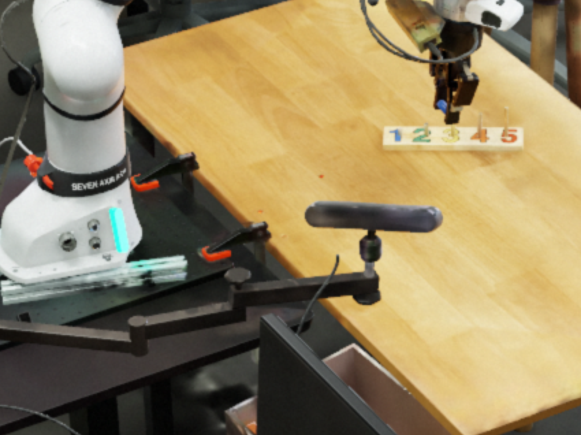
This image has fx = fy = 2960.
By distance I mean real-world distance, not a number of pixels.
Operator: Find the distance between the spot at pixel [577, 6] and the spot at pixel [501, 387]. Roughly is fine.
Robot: Approx. 4 feet
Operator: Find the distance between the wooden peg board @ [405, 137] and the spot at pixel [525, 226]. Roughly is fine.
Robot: Approx. 1 foot
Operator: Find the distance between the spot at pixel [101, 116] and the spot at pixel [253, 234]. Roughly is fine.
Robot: Approx. 1 foot
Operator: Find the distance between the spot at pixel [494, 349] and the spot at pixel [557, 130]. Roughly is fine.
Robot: Approx. 2 feet
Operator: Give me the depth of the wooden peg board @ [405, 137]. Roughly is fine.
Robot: Approx. 15 feet
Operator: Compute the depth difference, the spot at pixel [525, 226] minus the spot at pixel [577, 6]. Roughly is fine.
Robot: Approx. -3 feet
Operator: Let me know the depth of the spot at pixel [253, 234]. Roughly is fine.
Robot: Approx. 14 feet
